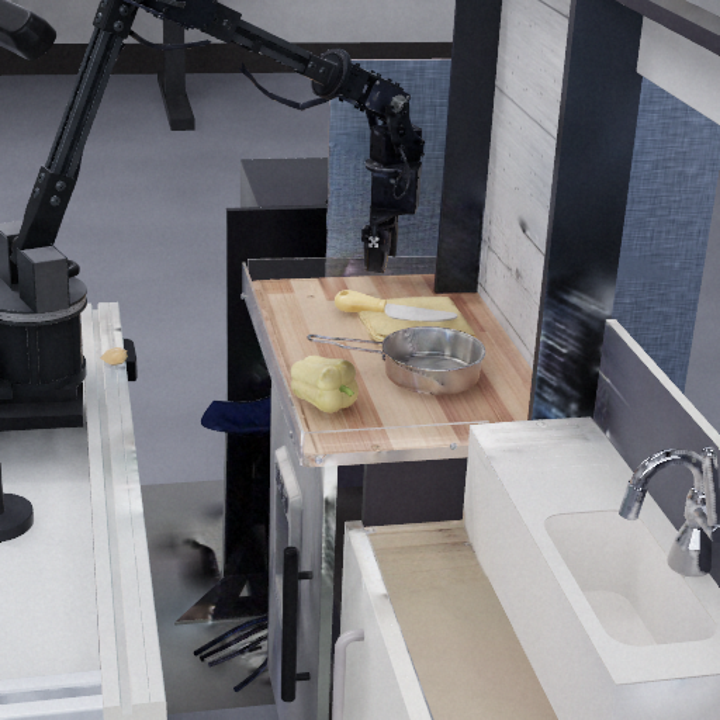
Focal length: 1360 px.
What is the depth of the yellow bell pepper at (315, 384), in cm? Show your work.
True size ~ 6.3 cm
Edge pixels: (291, 384), (358, 384)
Size in the image = 358 - 291 = 67 px
Depth = focal length * true size / size in the image = 1360 * 6.3 / 67 = 127.9 cm
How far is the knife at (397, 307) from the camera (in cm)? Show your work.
True size ~ 13.2 cm
Edge pixels: (334, 298), (456, 317)
Size in the image = sqrt((456 - 334)**2 + (317 - 298)**2) = 123 px
Depth = focal length * true size / size in the image = 1360 * 13.2 / 123 = 146.0 cm
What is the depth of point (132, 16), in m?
1.149
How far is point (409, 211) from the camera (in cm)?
136.7
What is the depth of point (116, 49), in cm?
115.5
